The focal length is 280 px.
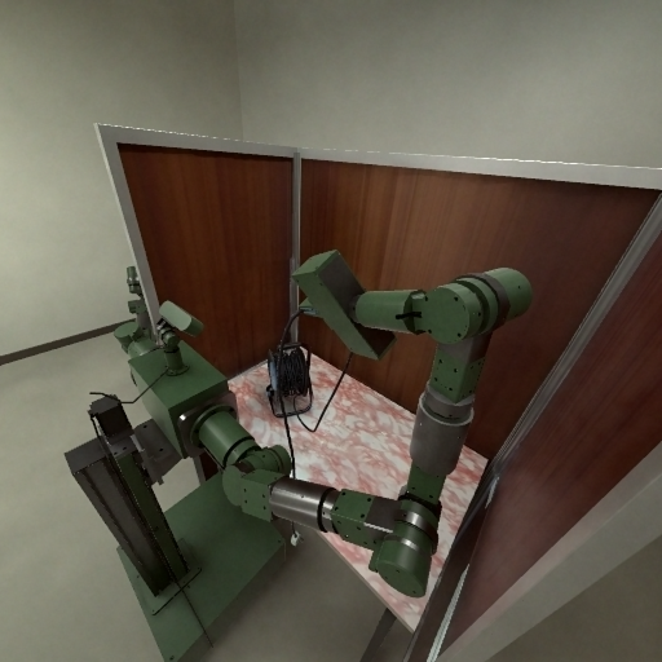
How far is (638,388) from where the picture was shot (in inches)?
15.03

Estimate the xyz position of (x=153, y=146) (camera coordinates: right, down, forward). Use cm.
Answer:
(-55.1, -57.1, 87.8)

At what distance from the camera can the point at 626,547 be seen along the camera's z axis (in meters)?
0.264

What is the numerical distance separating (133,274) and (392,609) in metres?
1.342

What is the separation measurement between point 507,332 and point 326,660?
146.8 cm

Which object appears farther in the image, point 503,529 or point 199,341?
point 199,341

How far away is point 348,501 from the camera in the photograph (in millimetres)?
443

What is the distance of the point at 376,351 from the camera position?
38.4cm

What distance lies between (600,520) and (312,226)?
133.5 centimetres

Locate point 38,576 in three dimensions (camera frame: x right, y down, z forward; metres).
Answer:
(-1.339, 1.120, 1.294)

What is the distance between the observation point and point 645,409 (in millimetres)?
336

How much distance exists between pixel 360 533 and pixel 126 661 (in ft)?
4.808

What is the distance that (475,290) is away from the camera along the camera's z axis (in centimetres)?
24.0

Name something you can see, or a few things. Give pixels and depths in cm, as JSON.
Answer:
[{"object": "black cable reel", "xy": [299, 378], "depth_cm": 117.4}]

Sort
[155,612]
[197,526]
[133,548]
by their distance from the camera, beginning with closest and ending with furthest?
[133,548] → [155,612] → [197,526]

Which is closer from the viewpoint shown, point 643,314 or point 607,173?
point 643,314

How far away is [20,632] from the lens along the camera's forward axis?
3.748 feet

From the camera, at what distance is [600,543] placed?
27.8 centimetres
